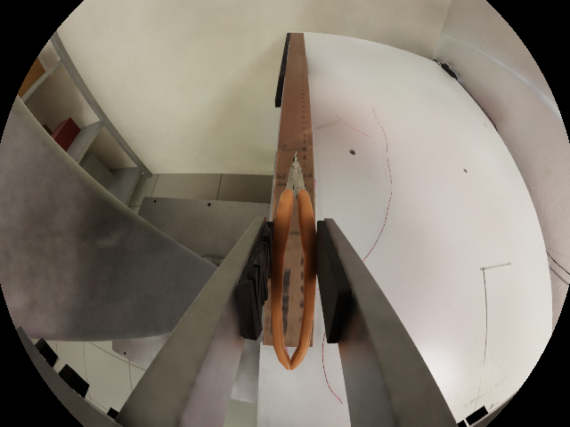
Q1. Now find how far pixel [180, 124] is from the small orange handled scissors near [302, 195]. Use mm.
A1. 905 mm

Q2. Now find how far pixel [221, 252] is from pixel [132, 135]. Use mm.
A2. 886 mm

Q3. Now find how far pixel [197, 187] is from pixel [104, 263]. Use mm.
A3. 1009 mm

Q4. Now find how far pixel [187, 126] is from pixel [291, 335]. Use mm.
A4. 919 mm

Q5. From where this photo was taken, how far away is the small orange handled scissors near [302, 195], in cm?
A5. 9.2 cm

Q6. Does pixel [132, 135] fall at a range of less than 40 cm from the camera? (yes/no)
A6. no

